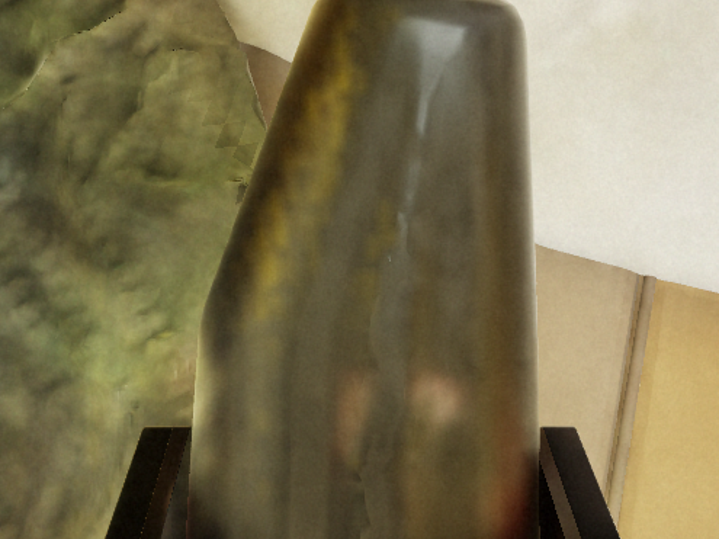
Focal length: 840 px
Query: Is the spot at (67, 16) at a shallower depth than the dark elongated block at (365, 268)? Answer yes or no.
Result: No
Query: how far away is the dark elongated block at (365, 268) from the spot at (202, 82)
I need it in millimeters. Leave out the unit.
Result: 234
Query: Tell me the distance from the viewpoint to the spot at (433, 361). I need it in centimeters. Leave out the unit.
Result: 11.6
